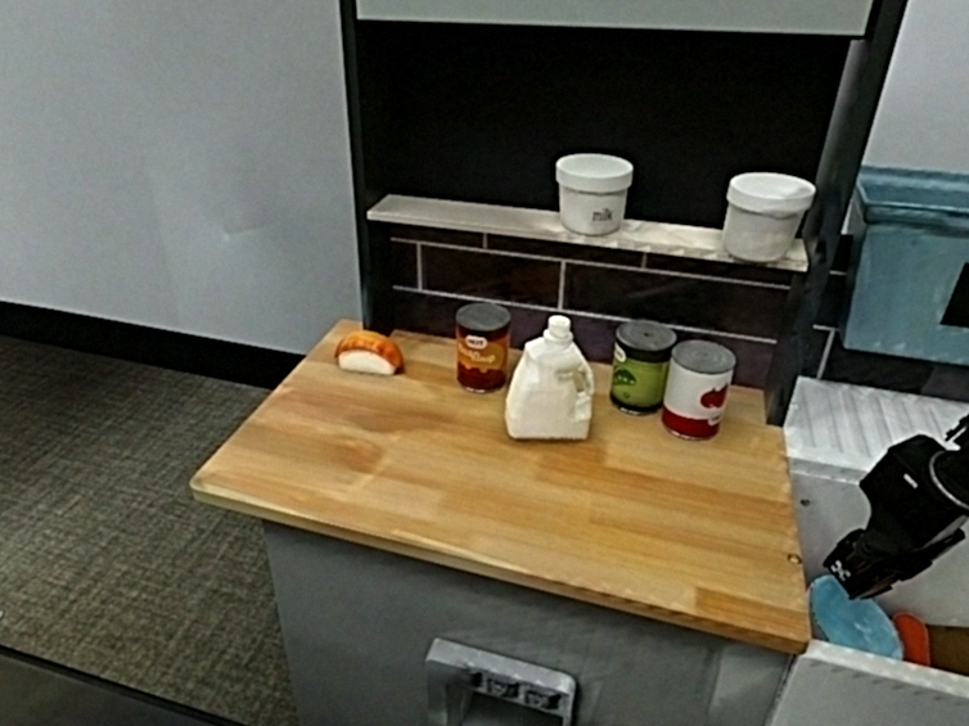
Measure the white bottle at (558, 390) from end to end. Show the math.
Actual span ~ 6.0 cm
Opposite edges: (510, 386), (593, 394)
Span in pixels = sqrt((593 - 510)**2 + (394 - 386)**2) = 83 px
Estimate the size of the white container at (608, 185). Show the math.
Actual span ~ 4.7 cm
Opposite edges: (560, 195), (627, 195)
Span in pixels = 627 - 560 = 67 px
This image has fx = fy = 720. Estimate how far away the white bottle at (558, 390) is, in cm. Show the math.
Depth = focal length * actual span / span in pixels = 720 * 6.0 / 83 = 52.0 cm
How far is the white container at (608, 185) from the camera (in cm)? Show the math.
Depth = focal length * actual span / span in pixels = 720 * 4.7 / 67 = 50.5 cm
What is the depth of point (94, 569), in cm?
114.7
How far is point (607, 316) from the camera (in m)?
0.597
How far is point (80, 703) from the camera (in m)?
0.390
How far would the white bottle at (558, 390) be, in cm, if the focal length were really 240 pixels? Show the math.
Depth = focal length * actual span / span in pixels = 240 * 6.0 / 83 = 17.3 cm
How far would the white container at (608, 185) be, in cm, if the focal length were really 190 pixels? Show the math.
Depth = focal length * actual span / span in pixels = 190 * 4.7 / 67 = 13.3 cm
